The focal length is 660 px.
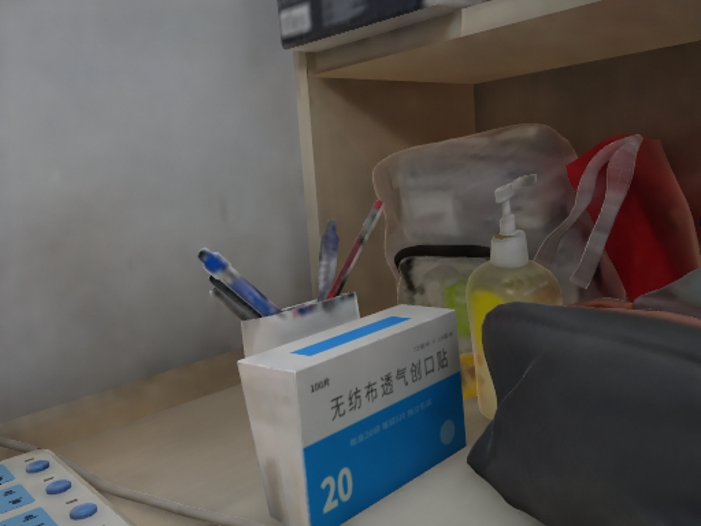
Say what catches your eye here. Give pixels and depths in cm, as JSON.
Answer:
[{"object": "off-white power cord", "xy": [86, 474], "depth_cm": 44.5}, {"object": "black pen", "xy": [234, 296], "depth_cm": 42.0}, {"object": "red writing utensil", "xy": [334, 289], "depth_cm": 48.3}]

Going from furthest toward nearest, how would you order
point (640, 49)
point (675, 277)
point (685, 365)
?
point (640, 49) > point (675, 277) > point (685, 365)

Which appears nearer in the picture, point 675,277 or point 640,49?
point 675,277

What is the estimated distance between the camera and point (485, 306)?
1.566ft

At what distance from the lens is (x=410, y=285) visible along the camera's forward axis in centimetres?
62.4

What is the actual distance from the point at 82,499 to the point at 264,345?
13.6 centimetres

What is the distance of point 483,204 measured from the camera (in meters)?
0.582

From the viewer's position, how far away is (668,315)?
308mm

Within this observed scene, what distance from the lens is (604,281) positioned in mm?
603

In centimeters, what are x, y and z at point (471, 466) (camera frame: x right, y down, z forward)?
(7.7, 12.9, 41.6)

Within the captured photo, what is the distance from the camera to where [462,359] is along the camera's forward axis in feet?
1.845

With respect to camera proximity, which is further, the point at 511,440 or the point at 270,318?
the point at 270,318

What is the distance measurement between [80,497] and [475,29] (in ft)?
1.341

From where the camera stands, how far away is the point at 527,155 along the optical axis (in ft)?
1.932

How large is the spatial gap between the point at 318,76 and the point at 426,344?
1.058 ft

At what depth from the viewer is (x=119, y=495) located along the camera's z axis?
42.7 cm

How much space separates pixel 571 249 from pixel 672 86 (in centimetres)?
22.0

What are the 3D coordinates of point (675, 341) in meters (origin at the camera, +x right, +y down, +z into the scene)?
(0.147, 0.036, 0.296)
